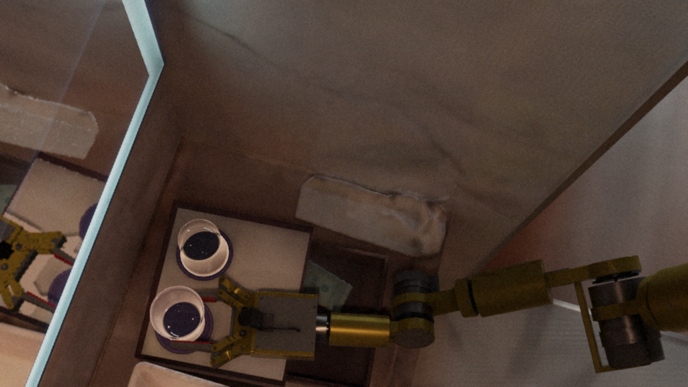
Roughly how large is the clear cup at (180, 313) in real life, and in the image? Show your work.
Actual span ≈ 7.5 cm
Edge pixels: (149, 313), (204, 313)
Span in pixels = 204 − 149 = 55 px
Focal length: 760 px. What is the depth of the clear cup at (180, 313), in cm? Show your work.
Distance = focal length × actual span / span in pixels = 760 × 7.5 / 55 = 103.6 cm
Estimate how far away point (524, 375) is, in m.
2.001
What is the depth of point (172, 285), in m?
1.189
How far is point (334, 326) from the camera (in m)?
1.114
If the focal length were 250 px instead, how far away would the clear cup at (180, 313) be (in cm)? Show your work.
Distance = focal length × actual span / span in pixels = 250 × 7.5 / 55 = 34.1 cm
